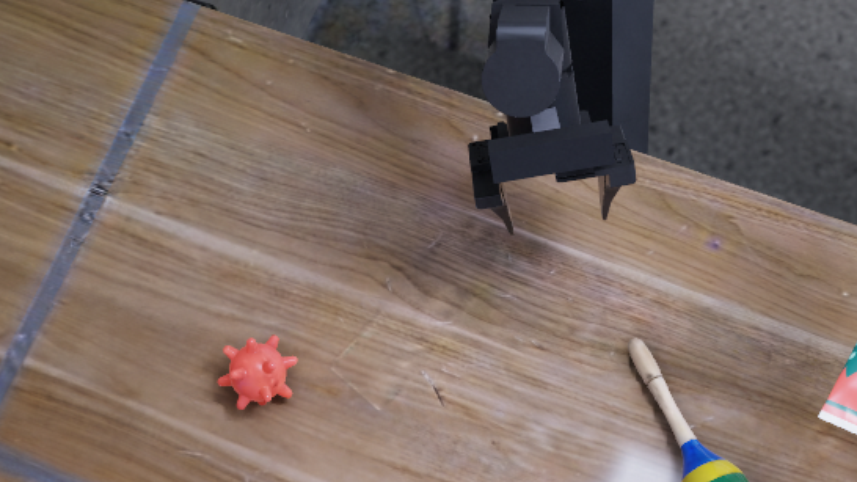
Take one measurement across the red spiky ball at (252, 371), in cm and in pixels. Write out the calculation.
Real size ≈ 7.1 cm
Opposite edges: (218, 379), (296, 362)
Size in the image = sqrt((296 - 218)^2 + (379 - 362)^2) = 80 px
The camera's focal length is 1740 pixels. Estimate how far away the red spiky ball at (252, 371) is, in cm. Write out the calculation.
Distance from the camera = focal length * real size / size in the image = 1740 * 7.1 / 80 = 154.4 cm
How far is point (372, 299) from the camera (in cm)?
157.3
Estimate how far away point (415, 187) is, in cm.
160.4
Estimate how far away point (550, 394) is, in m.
1.518
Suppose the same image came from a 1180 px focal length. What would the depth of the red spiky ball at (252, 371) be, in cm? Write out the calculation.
Distance from the camera = focal length * real size / size in the image = 1180 * 7.1 / 80 = 104.7 cm
